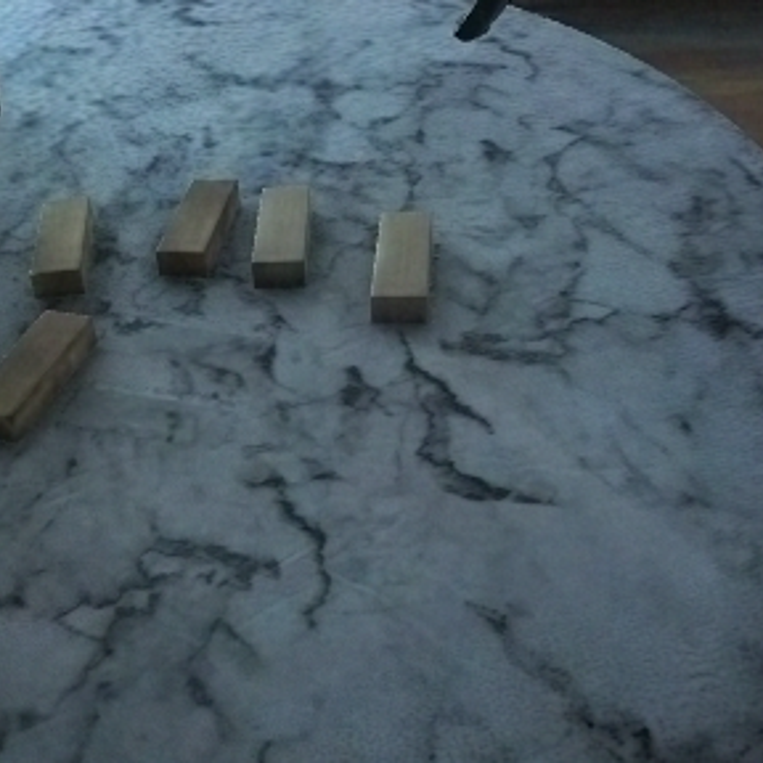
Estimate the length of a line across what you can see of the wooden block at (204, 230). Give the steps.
True size ~ 2.9 cm
Edges: (174, 215), (224, 240)
Size in the image = sqrt((224 - 174)**2 + (240 - 215)**2) = 56 px
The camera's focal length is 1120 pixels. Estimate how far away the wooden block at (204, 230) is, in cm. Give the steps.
Distance = focal length * true size / size in the image = 1120 * 2.9 / 56 = 58.0 cm
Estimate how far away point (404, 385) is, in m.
0.474
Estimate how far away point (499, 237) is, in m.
0.557
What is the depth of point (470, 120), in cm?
66.0
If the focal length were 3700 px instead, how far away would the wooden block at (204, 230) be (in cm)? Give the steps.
Distance = focal length * true size / size in the image = 3700 * 2.9 / 56 = 191.6 cm
